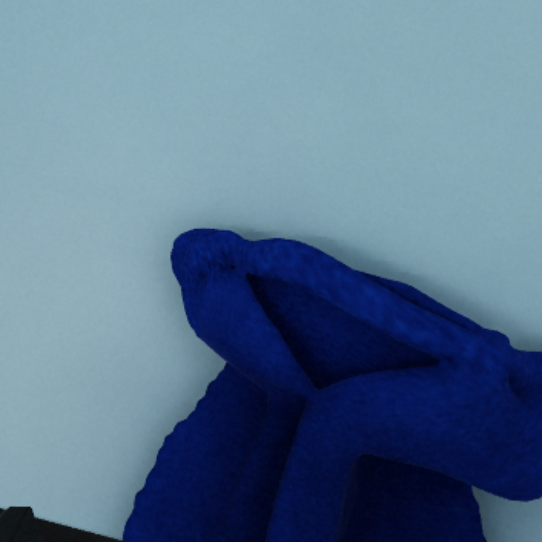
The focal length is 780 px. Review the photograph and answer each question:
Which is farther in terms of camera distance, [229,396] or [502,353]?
[229,396]

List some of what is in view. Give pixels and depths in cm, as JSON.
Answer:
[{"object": "blue cloth", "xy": [292, 461], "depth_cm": 19.8}]

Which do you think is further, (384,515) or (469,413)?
(384,515)

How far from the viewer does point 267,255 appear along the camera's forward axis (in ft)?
0.664

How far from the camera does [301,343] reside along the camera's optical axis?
0.221m

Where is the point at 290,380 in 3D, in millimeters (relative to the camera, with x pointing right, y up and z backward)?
(5, -28, -204)

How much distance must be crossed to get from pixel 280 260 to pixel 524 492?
8.4 cm

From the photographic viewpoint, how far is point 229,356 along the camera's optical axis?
212mm

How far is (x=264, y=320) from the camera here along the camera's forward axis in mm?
205

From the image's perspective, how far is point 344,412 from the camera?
19.3 cm

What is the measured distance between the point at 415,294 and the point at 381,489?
0.059 metres

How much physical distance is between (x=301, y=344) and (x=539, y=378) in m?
0.064

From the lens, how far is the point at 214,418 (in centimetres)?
22.8

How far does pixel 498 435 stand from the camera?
0.652 ft

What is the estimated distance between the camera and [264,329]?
205 mm

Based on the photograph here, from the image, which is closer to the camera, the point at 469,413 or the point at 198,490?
the point at 469,413

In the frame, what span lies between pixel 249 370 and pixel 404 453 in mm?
46

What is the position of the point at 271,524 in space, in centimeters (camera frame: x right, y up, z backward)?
(0.0, -6.4, -19.9)
